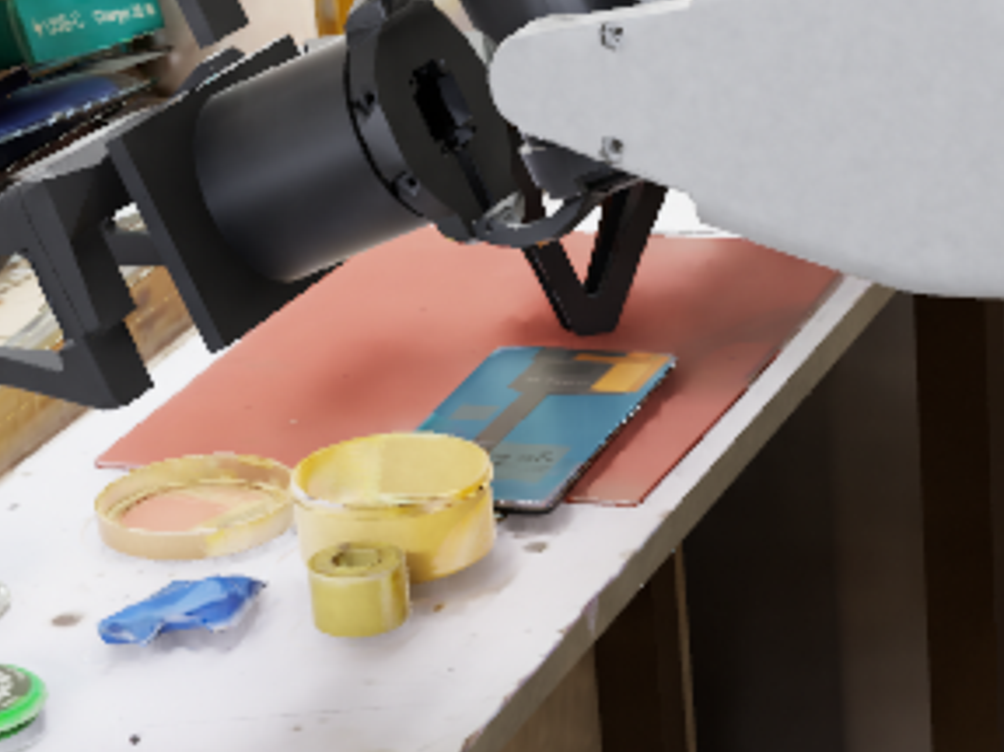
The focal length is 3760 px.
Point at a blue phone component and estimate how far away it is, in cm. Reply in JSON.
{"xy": [571, 396], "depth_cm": 126.6}
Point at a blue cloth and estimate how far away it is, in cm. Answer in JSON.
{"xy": [215, 613], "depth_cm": 112.9}
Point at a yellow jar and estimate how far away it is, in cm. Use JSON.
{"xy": [411, 484], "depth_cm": 119.8}
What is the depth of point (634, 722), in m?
2.264
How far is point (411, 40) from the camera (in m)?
1.026
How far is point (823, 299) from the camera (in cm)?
135.2
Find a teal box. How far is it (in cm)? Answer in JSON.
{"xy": [127, 8], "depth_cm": 154.1}
